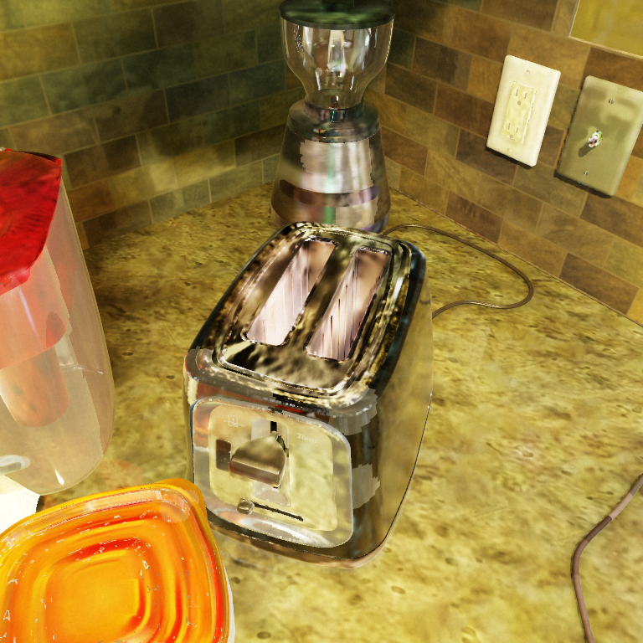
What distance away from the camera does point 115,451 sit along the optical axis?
0.59 metres

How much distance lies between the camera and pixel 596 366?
689 mm

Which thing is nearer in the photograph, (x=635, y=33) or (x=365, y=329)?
(x=365, y=329)

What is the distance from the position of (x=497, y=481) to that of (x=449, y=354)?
0.564 ft

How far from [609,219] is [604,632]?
0.46m

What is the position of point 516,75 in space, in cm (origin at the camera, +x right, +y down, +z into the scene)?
(23.4, -29.5, 72.5)

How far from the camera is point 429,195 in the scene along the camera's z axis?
931mm

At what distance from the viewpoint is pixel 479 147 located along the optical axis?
82.0 centimetres

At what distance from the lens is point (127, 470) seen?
0.57 meters

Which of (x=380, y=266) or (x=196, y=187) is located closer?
(x=380, y=266)

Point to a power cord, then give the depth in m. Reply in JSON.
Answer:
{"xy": [583, 543], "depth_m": 0.518}

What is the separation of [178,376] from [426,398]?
0.27m

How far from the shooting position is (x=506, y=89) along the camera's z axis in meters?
0.74

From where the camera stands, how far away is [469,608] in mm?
481

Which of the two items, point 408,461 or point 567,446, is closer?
point 408,461

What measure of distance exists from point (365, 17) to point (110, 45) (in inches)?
11.99

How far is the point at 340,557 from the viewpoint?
48.6 centimetres

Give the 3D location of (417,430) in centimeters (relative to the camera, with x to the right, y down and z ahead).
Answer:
(8.7, 9.9, 54.8)
